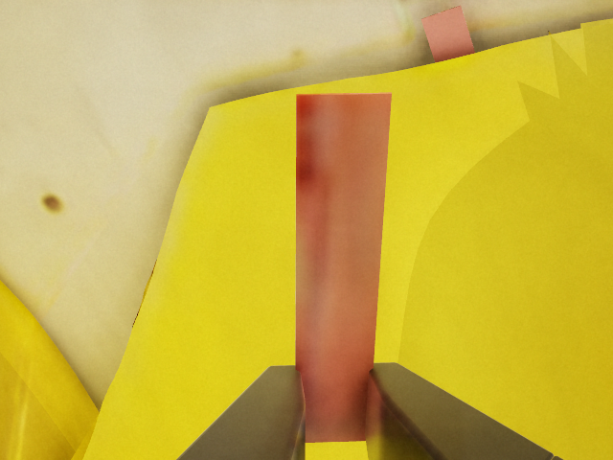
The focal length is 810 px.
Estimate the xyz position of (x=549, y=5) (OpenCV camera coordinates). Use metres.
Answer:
(0.060, -0.055, 0.202)

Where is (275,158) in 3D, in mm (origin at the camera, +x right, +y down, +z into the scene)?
(-8, -18, 208)

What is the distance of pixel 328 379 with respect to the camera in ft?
0.337

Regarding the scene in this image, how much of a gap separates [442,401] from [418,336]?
0.105 metres

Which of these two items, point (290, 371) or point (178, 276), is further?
point (178, 276)

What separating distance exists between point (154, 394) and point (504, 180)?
0.104 m

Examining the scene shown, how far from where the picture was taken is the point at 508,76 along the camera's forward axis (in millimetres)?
194

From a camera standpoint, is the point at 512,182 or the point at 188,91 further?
the point at 188,91

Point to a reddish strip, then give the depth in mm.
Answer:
[341,218], 91 mm

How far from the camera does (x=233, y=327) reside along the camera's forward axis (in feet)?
0.684

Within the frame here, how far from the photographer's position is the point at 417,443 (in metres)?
0.080

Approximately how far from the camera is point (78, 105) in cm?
23.1

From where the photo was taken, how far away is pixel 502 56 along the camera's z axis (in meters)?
0.195

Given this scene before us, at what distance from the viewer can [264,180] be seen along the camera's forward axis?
209 mm

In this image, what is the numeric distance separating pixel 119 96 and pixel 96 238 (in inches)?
2.01

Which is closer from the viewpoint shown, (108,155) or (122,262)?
(108,155)

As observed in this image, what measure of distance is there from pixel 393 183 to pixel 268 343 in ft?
0.166

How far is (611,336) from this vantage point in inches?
7.04
